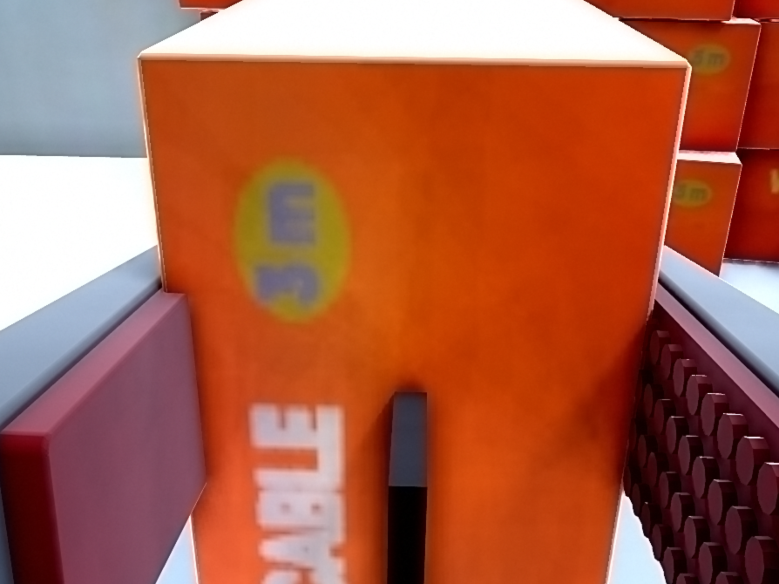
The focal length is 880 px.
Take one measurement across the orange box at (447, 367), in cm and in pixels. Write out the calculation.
Actual size ≈ 4.3 cm
Opposite edges: (195, 367), (643, 367)
Size in the image = 643 - 195 = 448 px
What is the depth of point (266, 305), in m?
0.082
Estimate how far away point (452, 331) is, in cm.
8.3
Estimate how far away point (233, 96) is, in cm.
7.4
